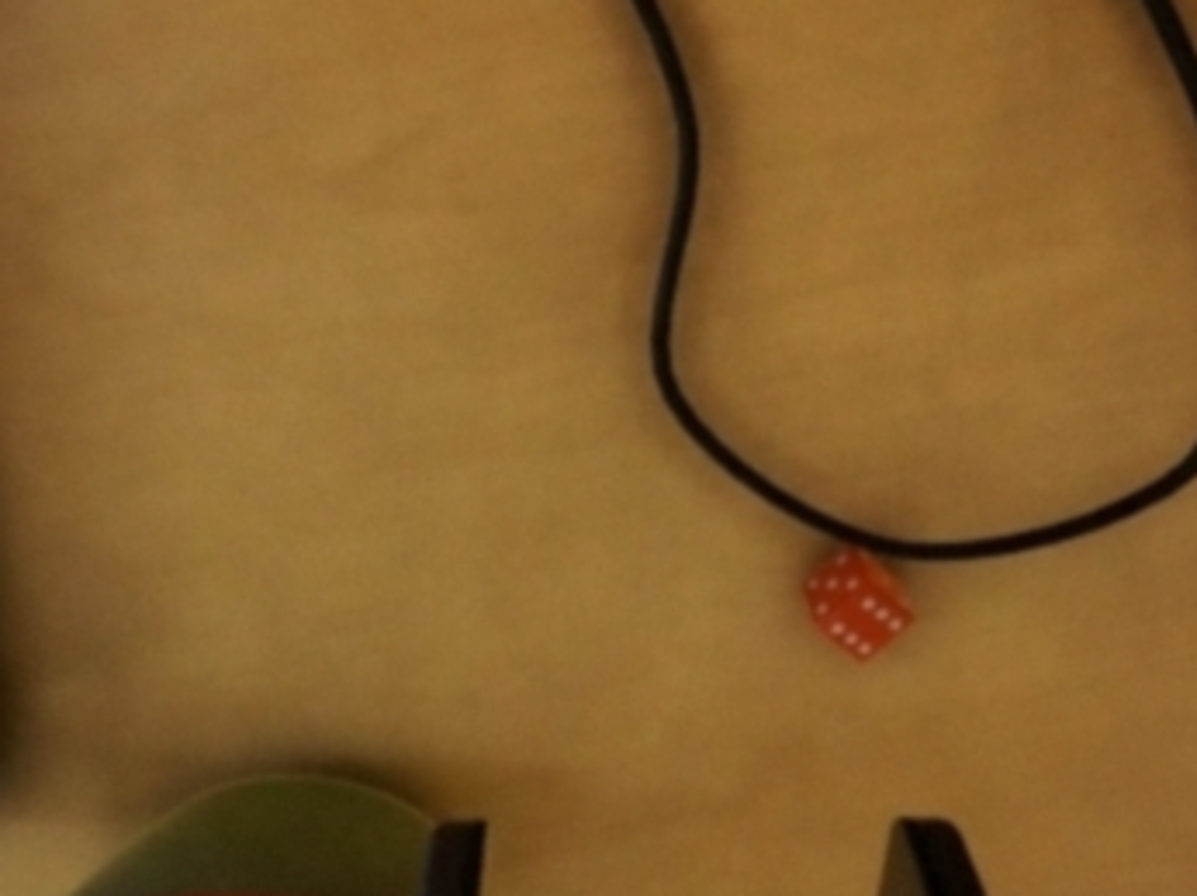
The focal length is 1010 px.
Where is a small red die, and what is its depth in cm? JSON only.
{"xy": [866, 620], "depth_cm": 20.4}
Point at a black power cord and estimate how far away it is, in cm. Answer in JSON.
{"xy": [1191, 465], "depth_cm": 16.8}
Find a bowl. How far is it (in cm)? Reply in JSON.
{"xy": [340, 866], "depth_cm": 20.4}
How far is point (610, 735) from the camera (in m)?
0.239
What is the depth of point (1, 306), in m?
0.180
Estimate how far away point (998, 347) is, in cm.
19.2
